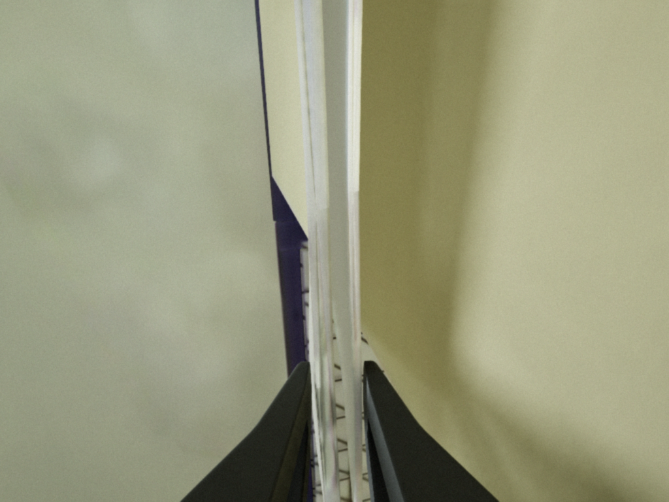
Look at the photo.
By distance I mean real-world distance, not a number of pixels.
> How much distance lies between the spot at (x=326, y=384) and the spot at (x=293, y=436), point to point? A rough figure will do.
2 cm
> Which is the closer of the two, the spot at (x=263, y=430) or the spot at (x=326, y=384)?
The spot at (x=263, y=430)
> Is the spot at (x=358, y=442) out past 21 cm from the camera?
Nope
